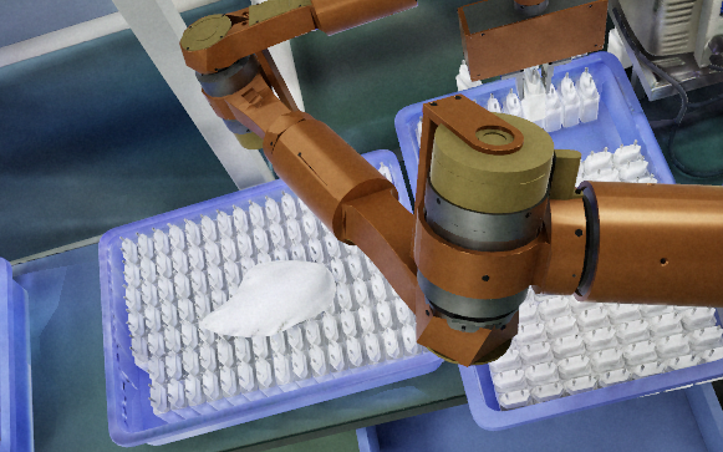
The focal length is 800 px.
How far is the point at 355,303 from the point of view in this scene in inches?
42.49

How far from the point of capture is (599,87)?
47.03 inches

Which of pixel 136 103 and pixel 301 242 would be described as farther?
pixel 136 103

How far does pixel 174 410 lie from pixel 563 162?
0.728 meters

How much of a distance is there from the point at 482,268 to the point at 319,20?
1.201 ft

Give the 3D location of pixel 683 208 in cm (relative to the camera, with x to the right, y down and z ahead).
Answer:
(20.3, -1.1, 51.1)

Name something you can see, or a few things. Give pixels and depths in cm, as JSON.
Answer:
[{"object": "white sheet", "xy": [270, 284], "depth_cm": 104.9}, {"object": "dark grey cord", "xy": [685, 96], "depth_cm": 105.2}]

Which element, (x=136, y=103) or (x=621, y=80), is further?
(x=136, y=103)

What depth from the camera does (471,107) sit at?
0.525 meters

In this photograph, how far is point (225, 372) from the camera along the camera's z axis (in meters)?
1.048

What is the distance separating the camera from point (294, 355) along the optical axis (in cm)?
104.1

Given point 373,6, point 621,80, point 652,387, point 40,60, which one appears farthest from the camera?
point 40,60

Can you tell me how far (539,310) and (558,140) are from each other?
297mm

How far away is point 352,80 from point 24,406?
2.335 feet

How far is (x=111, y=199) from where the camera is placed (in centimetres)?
131.5

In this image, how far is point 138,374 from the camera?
45.42 inches

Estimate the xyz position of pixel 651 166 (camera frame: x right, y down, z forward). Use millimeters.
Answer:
(384, -79, 1073)

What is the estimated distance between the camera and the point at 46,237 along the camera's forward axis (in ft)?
4.288
